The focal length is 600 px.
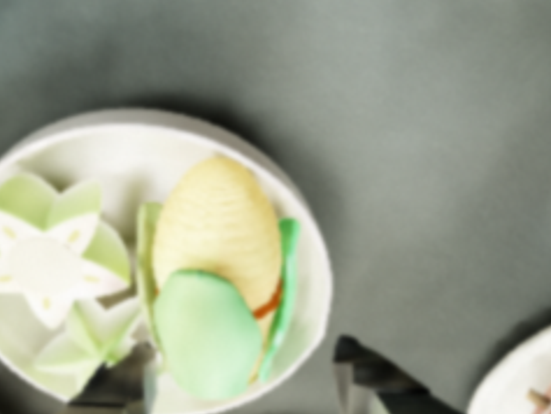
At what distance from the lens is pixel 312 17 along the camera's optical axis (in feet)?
0.552

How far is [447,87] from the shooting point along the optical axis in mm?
183

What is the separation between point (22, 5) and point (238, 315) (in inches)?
4.27

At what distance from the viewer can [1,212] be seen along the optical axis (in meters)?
0.150

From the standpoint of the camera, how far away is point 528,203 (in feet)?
0.684

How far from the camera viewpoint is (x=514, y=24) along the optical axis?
6.81 inches

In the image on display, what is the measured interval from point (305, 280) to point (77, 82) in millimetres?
96

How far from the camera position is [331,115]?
0.606 ft

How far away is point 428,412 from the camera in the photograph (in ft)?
0.350

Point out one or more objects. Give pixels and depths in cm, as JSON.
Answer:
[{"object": "green vegetable", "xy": [191, 338], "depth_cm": 16.3}]

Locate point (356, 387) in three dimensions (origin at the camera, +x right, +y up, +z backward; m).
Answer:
(0.017, -0.037, -0.121)

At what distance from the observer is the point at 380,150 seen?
19.3 centimetres

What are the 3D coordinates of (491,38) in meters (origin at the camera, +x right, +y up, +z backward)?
(0.068, 0.052, -0.175)
